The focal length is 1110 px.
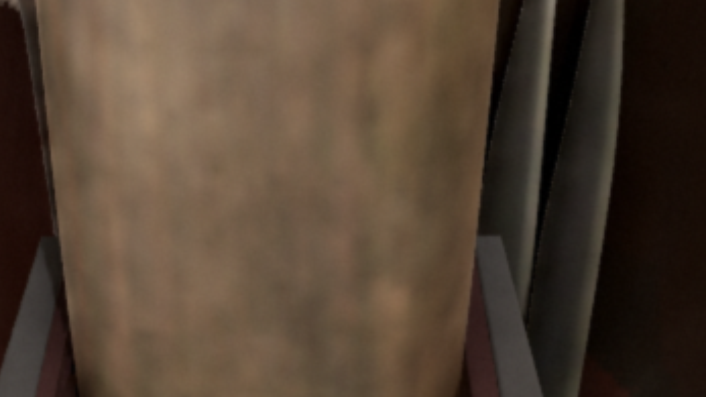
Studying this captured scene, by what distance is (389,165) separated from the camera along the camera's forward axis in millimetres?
102

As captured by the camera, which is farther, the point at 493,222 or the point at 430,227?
the point at 493,222

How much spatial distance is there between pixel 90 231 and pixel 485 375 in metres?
0.046

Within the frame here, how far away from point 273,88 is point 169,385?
3.6 cm

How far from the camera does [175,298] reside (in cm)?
10.8

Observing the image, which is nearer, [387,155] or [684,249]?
[387,155]

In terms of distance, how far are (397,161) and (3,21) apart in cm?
12.8

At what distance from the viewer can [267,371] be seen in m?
0.113

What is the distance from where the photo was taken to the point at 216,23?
0.094 m

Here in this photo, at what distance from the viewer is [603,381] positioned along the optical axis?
0.748 ft

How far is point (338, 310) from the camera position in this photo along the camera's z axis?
0.359 feet

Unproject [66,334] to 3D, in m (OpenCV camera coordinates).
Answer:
(-0.032, 0.015, 0.124)

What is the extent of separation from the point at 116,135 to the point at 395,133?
0.99 inches

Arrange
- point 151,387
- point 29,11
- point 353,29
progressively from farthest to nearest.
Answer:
point 29,11
point 151,387
point 353,29

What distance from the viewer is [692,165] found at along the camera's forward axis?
7.89 inches

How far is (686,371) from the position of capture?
0.730 ft

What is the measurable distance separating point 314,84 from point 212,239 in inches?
0.73

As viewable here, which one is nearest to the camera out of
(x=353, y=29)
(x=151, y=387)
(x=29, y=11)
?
(x=353, y=29)

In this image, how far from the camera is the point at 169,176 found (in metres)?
0.101

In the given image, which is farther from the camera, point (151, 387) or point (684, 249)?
point (684, 249)

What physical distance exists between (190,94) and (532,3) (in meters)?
0.101

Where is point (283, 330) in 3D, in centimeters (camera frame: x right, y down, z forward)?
(-0.7, 1.3, 11.0)

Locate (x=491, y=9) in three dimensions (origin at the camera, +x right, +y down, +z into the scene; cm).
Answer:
(1.2, -1.7, 10.0)
